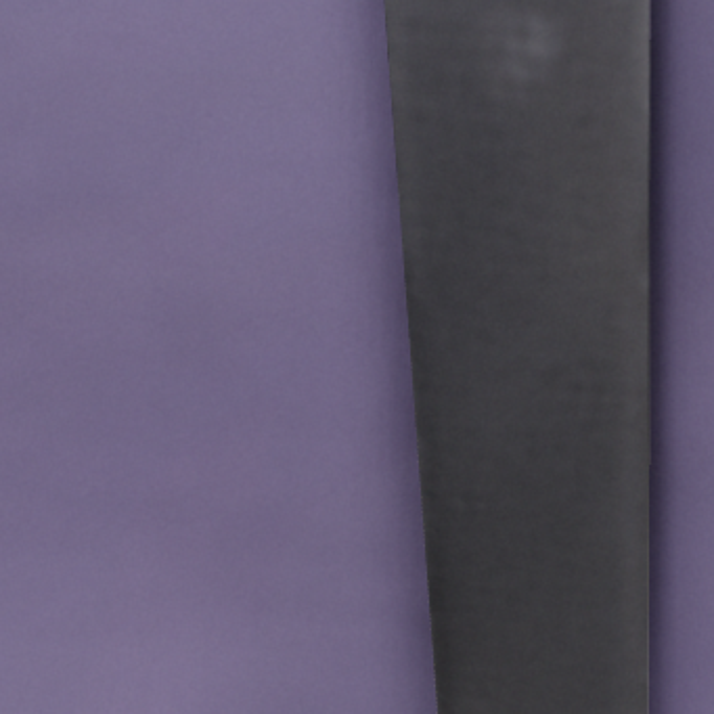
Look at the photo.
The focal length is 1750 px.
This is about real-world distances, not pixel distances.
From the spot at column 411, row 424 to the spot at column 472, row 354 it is 9 mm.
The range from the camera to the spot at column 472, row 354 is 115 mm.
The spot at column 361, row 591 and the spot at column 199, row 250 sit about 29 mm from each other.
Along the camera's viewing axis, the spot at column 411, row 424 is 121 mm out.
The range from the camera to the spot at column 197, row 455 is 125 mm.
